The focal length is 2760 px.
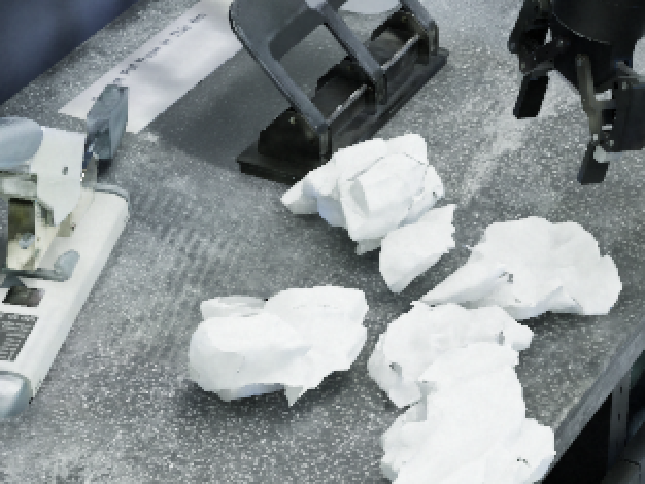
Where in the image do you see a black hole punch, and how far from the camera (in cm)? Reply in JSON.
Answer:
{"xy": [279, 159], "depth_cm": 232.2}

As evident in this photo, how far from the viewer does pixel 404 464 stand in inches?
75.22

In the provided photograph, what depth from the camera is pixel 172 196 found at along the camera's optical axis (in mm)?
2296

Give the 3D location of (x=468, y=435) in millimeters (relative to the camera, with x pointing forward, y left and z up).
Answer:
(1921, -101, -134)

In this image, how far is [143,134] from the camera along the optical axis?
7.827 feet

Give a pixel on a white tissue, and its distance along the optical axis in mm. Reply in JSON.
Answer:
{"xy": [520, 274], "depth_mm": 2124}

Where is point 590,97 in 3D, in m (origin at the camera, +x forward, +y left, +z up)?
(2.033, -0.197, 0.106)

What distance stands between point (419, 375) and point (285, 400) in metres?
0.102

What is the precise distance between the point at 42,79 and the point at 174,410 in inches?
21.09

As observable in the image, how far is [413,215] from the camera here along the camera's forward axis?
87.05 inches

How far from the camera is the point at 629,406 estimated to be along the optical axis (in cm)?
239.7

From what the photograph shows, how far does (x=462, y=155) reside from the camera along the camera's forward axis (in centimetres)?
236.0

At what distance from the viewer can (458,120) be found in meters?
2.413

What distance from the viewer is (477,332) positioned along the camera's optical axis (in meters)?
2.063

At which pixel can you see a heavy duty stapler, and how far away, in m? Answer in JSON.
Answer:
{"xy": [34, 246], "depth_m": 2.097}

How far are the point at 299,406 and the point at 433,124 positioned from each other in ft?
1.463
